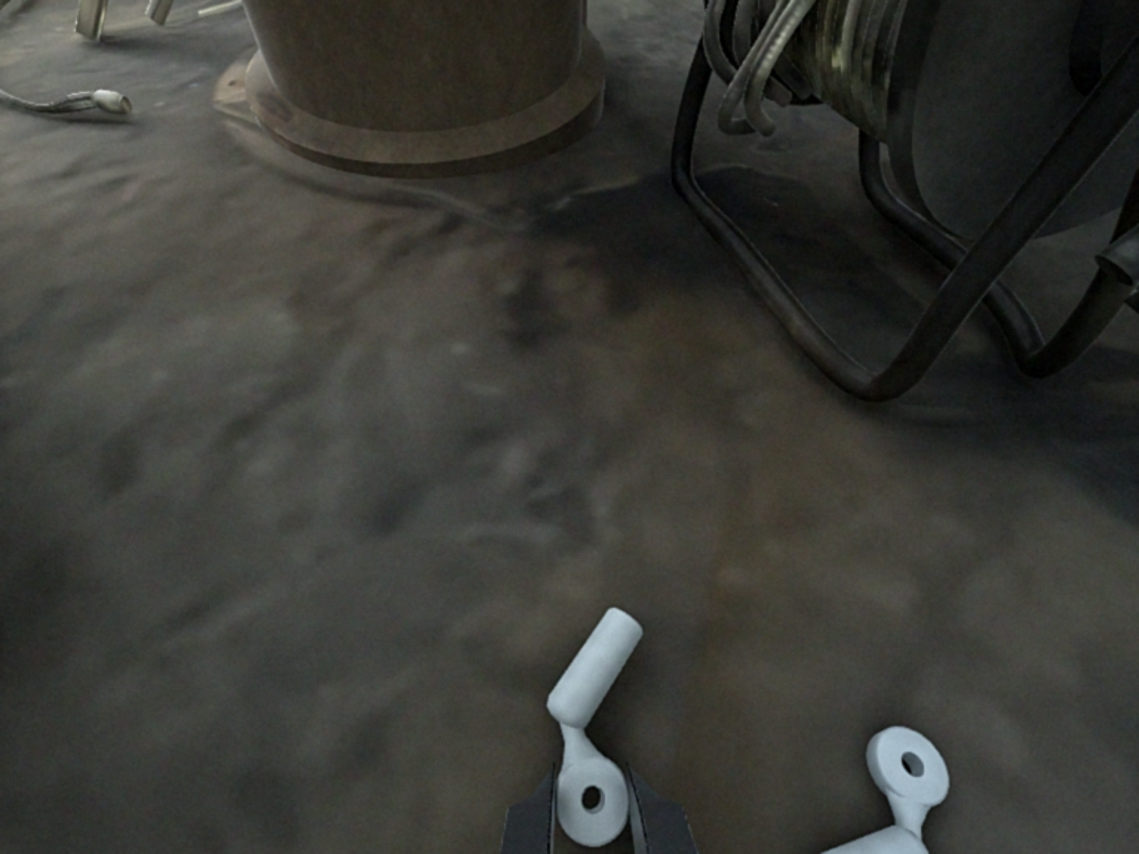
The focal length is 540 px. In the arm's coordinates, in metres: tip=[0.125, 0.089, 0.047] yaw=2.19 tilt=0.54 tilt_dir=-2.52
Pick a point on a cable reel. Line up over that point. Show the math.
Cable reel: pixel (1034, 108)
Where the gripper would land: (589, 770)
Offset right in the picture ~ 0.185 m
Offset up in the picture ~ 0.224 m
Picture right, in the arm's axes = (cos(yaw), sin(yaw)) = (cos(2.19), sin(2.19)) = (-0.580, 0.814)
Picture up, in the arm's axes = (-sin(yaw), cos(yaw)) = (-0.814, -0.580)
Move = offset right * picture right + offset up * picture up = 0.185 * (-0.580, 0.814) + 0.224 * (-0.814, -0.580) = (-0.290, 0.021) m
Goal = tip + move = (0.125, 0.089) + (-0.290, 0.021) = (-0.165, 0.110) m
Length of the move = sqrt((-0.290)**2 + 0.021**2) = 0.291 m
Lined up before the move (within 0.02 m)? 0.291 >= 0.02, so no
